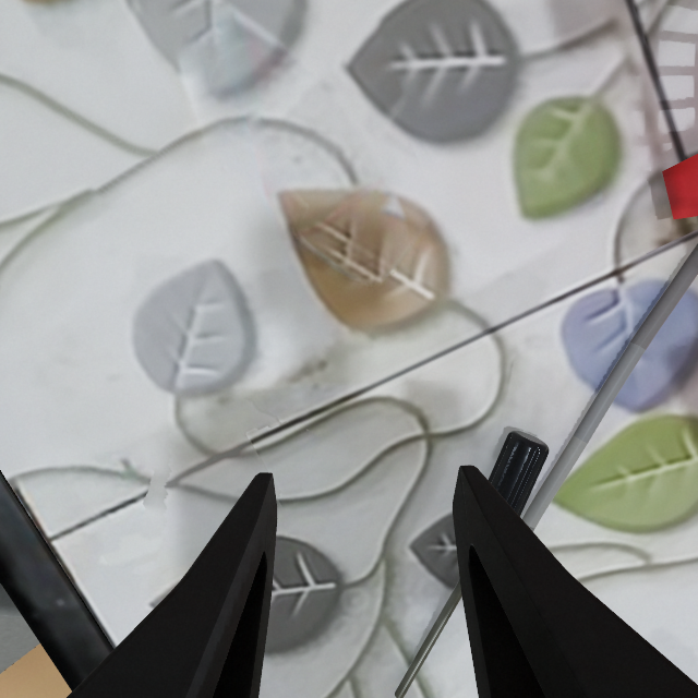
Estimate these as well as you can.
Which lies at the greater depth: the gray cable located at 610,395 or the spot at pixel 517,527? Answer: gray cable located at 610,395
Which lies at the greater depth: the spot at pixel 241,639 or the spot at pixel 522,483? Answer: spot at pixel 522,483
Which lies at the greater depth: the spot at pixel 551,615 or the spot at pixel 3,664? Answer: spot at pixel 3,664
The spot at pixel 218,593 closer than 5 cm to the lens? Answer: No
Find out if the spot at pixel 533,574 is farther than 9 cm from the camera Answer: No
Next, the distance between the gray cable located at 610,395 and the spot at pixel 517,527. I need it in cm. Digits only. Answer: 10.6
